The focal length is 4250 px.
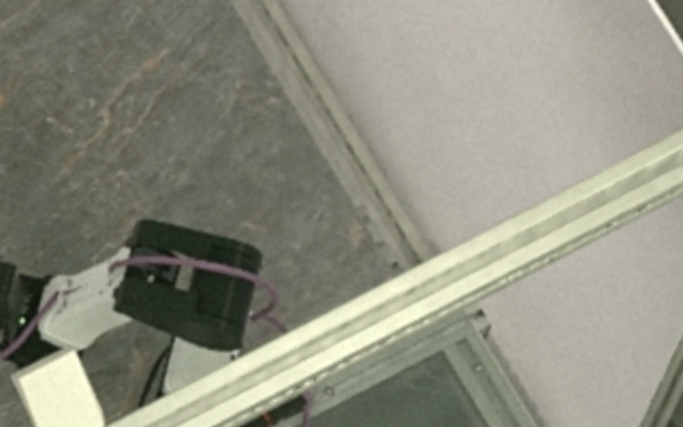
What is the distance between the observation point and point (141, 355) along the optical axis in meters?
4.366

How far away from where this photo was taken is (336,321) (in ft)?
10.949

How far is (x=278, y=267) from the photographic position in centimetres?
441.3

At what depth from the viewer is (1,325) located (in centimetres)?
418.0

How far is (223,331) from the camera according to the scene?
3.955 m

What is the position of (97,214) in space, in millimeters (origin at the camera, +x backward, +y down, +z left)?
(-4418, 1, 254)

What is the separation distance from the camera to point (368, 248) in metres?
4.430

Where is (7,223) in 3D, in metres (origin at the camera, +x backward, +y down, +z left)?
(-4.406, 0.010, 0.347)

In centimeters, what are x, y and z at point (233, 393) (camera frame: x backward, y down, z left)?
(-332.1, 14.1, 8.4)

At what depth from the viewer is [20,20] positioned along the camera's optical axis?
176.76 inches

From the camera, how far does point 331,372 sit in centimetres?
334.9

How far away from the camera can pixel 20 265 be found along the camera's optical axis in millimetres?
4390
